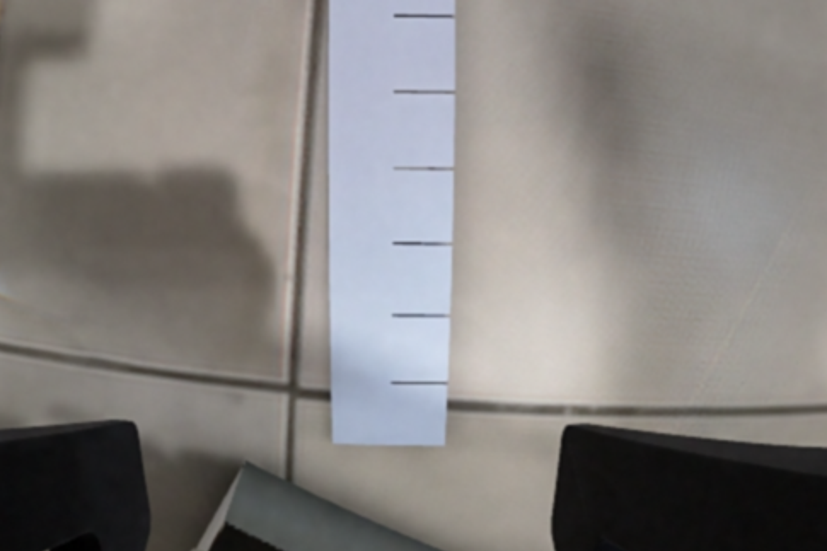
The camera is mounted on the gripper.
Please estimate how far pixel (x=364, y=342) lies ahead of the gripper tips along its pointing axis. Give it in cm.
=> It's 11.4 cm.
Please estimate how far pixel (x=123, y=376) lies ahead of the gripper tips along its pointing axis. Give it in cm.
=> It's 11.9 cm.
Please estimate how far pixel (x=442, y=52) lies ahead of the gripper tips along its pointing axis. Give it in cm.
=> It's 11.3 cm.
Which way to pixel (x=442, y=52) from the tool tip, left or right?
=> Right, as far as I can tell.
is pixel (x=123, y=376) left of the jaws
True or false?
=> True
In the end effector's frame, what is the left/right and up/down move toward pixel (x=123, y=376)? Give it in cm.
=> Shift 7.4 cm left and 3.8 cm down.
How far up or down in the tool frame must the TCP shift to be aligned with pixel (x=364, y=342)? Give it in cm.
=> Move the gripper 2.3 cm down.
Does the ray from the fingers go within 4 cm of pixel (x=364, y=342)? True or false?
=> True
